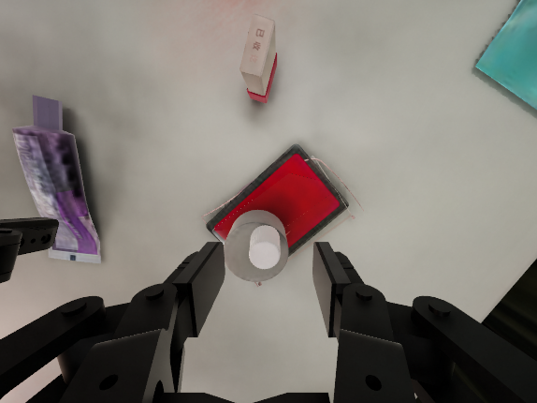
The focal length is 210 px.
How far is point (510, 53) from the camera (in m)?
0.190
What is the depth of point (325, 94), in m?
0.202
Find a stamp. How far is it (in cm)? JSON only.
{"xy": [258, 82], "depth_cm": 14.8}
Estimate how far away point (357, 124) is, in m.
0.208
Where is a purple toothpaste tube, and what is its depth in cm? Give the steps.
Pixel: (53, 193)
Edges: (33, 94), (74, 260)
Size in pixels = sqrt((74 - 33)^2 + (260 - 94)^2) = 171 px
Actual size ≈ 15.9 cm
Depth = focal length * actual size / size in pixels = 210 * 15.9 / 171 = 19.5 cm
